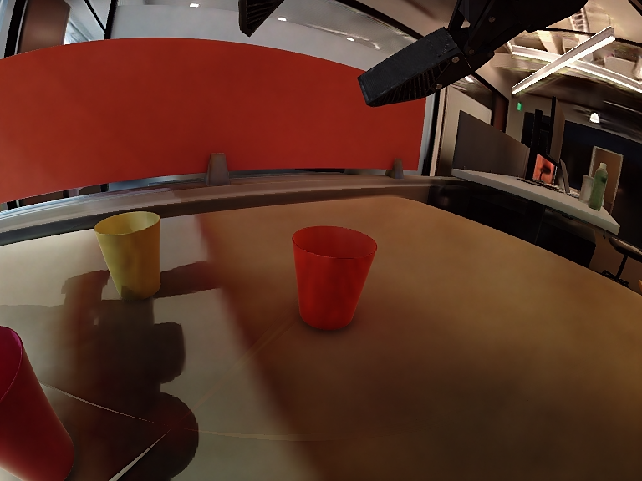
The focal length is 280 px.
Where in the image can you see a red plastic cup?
(335, 292)

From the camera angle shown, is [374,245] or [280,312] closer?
[374,245]

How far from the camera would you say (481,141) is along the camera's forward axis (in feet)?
4.132

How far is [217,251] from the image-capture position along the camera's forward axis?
38.5cm

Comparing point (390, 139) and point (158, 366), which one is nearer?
point (158, 366)

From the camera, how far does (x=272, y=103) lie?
1.953 ft

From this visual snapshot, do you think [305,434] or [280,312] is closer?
[305,434]

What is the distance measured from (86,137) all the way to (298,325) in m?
0.538

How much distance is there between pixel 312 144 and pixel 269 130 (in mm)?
129

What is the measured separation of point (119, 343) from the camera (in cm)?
19.0

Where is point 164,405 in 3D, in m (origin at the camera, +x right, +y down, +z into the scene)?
(-0.109, 0.114, 0.148)

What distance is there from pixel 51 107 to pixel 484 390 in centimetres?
77.2

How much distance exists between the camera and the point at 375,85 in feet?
0.512

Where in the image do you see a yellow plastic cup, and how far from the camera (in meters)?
(141,253), 0.234 meters

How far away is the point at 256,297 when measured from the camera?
0.953 ft

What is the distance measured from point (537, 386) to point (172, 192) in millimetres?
654

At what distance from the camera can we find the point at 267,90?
57.6 centimetres

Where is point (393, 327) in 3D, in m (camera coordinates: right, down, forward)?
(0.072, 0.087, 0.262)

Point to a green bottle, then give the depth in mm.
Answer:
(601, 174), 717 mm

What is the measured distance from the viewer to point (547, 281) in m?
0.375
